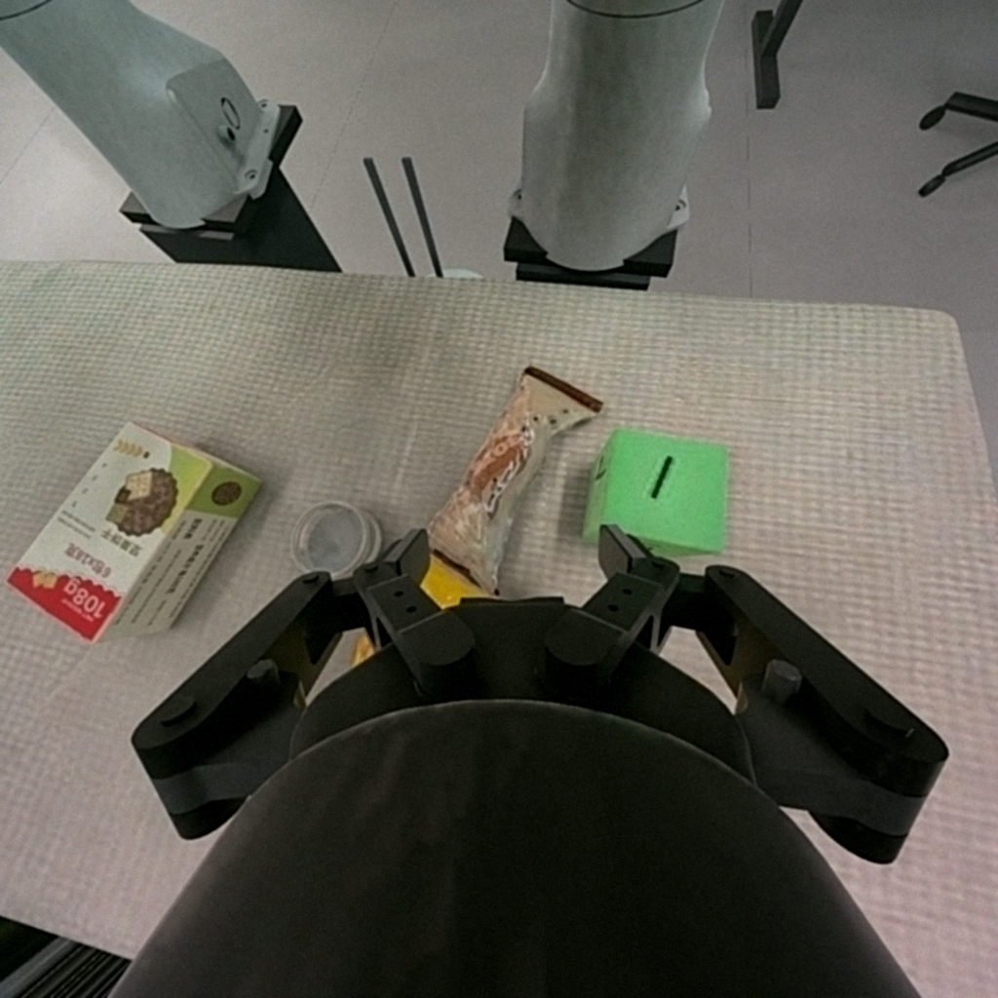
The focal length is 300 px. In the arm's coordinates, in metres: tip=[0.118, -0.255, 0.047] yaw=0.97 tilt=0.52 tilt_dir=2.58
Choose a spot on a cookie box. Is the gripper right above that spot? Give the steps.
Cookie box: pixel (108, 541)
Going straight down, the gripper lands at: (517, 551)
Error right in the picture ≈ -0.314 m
Error up in the picture ≈ 0.010 m
Picture right, in the arm's axes = (cos(yaw), sin(yaw)) = (cos(0.97), sin(0.97)) = (0.565, 0.825)
Picture up, in the arm's axes = (-sin(yaw), cos(yaw)) = (-0.825, 0.565)
Move = error right × picture right + error up × picture up = -0.314 × (0.565, 0.825) + 0.010 × (-0.825, 0.565) = (-0.186, -0.253) m
Target = tip + move = (0.118, -0.255) + (-0.186, -0.253) = (-0.068, -0.508) m
Distance to move = √((-0.186)² + (-0.253)²) = 0.314 m
Lined up (within 0.02 m)? 0.314 ≥ 0.02, so no
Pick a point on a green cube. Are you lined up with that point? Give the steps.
Green cube: pixel (678, 514)
Going straight down, the gripper lands at: (517, 551)
Error right in the picture ≈ 0.099 m
Error up in the picture ≈ 0.016 m
Picture right, in the arm's axes = (cos(yaw), sin(yaw)) = (cos(0.97), sin(0.97)) = (0.565, 0.825)
Picture up, in the arm's axes = (-sin(yaw), cos(yaw)) = (-0.825, 0.565)
Move = error right × picture right + error up × picture up = 0.099 × (0.565, 0.825) + 0.016 × (-0.825, 0.565) = (0.043, 0.091) m
Target = tip + move = (0.118, -0.255) + (0.043, 0.091) = (0.161, -0.164) m
Distance to move = √(0.043² + 0.091²) = 0.101 m
Lined up (within 0.02 m)? 0.101 ≥ 0.02, so no
